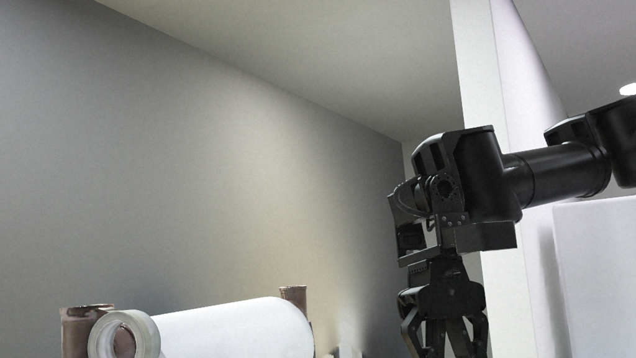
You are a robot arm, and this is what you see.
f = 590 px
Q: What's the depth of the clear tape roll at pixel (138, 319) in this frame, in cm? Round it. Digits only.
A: 35
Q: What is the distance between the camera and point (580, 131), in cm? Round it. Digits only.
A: 82
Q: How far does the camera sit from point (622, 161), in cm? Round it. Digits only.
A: 80
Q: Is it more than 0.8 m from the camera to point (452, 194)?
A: no
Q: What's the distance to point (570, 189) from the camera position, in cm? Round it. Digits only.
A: 77
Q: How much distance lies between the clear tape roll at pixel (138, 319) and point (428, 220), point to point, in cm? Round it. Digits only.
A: 41
